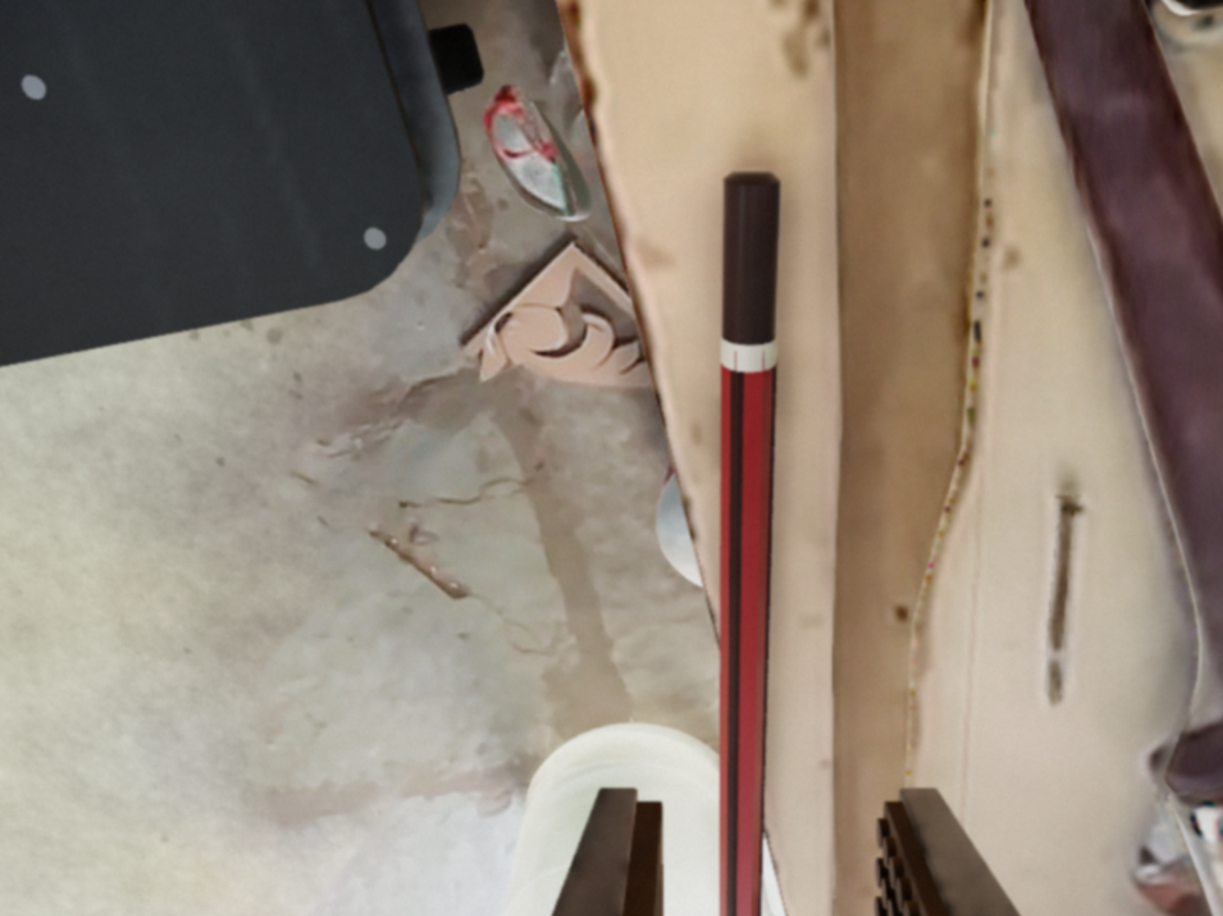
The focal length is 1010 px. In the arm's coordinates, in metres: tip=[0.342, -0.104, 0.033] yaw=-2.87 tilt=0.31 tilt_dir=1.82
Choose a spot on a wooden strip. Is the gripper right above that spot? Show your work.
Wooden strip: pixel (917, 26)
Spot straight below the gripper: (751, 628)
Offset right in the picture ≈ 0.019 m
Offset up in the picture ≈ 0.089 m
Picture right, in the arm's axes = (cos(yaw), sin(yaw)) = (cos(-2.87), sin(-2.87)) = (-0.963, -0.268)
Picture up, in the arm's axes = (-sin(yaw), cos(yaw)) = (0.268, -0.963)
Move = offset right × picture right + offset up × picture up = 0.019 × (-0.963, -0.268) + 0.089 × (0.268, -0.963) = (0.006, -0.091) m
New position = tip + move = (0.342, -0.104) + (0.006, -0.091) = (0.348, -0.195) m
Length of the move = √(0.006² + (-0.091)²) = 0.091 m
Lined up (within 0.02 m)? 0.091 ≥ 0.02, so no
